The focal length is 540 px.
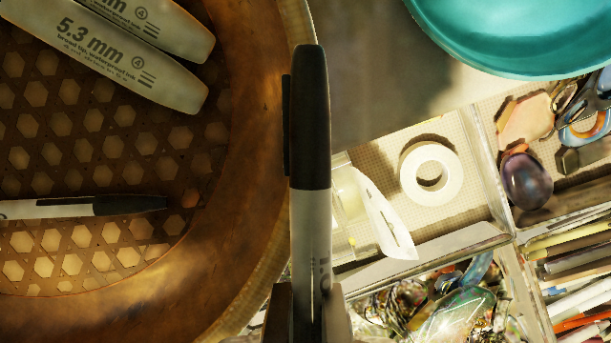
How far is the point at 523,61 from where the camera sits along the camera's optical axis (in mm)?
214

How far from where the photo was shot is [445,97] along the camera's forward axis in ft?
0.783

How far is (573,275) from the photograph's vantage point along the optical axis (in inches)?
17.20

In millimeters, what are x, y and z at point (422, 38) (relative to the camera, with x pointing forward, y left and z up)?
(233, -51, 58)

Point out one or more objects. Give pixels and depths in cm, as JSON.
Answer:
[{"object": "clear tape dispenser", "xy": [361, 203], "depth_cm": 40.2}, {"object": "peach angular slab", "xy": [520, 127], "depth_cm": 43.7}, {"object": "marker", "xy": [69, 20], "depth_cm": 21.0}]

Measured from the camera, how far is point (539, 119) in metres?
0.435

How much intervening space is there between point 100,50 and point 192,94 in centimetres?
3.9

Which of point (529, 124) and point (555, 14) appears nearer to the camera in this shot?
point (555, 14)

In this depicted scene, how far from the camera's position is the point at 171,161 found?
237 mm

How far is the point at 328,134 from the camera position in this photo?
0.148 metres

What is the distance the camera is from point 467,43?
0.223 meters

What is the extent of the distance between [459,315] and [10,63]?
1.138 feet

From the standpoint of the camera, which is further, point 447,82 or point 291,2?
point 447,82

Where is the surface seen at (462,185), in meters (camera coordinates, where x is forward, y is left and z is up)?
(0.455, -0.133, -0.012)

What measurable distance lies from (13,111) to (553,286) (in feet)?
1.366

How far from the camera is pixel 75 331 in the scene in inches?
9.52

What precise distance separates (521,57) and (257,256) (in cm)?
13.4

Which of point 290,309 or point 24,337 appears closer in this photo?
point 290,309
